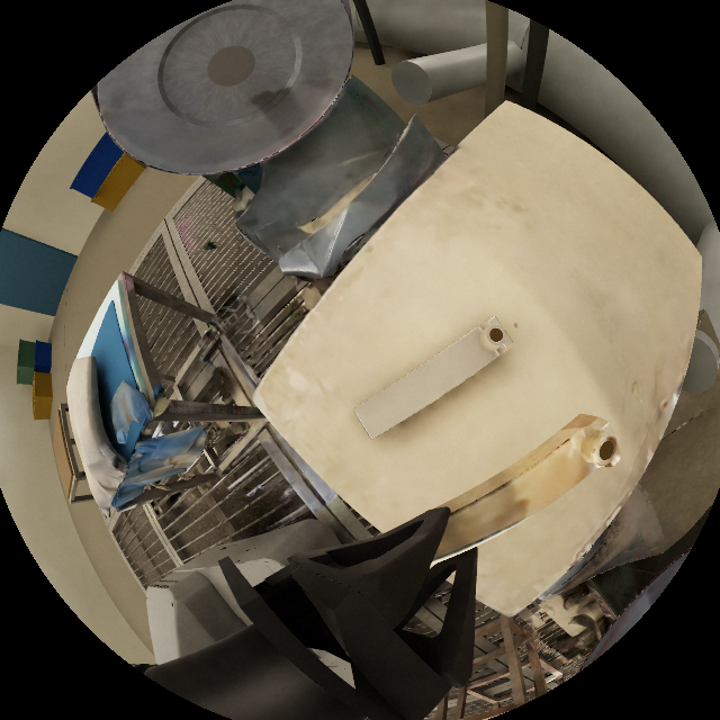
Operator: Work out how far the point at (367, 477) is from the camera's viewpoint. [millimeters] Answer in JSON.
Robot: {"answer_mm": 205}
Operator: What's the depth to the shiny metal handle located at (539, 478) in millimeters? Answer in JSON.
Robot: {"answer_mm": 100}
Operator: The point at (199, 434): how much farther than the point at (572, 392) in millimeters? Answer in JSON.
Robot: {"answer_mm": 254}
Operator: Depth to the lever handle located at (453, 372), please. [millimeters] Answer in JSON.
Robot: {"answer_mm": 178}
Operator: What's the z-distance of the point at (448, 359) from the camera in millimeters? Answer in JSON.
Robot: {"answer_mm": 180}
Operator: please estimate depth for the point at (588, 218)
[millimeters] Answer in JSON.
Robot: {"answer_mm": 169}
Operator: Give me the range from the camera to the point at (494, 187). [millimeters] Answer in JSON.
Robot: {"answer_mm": 199}
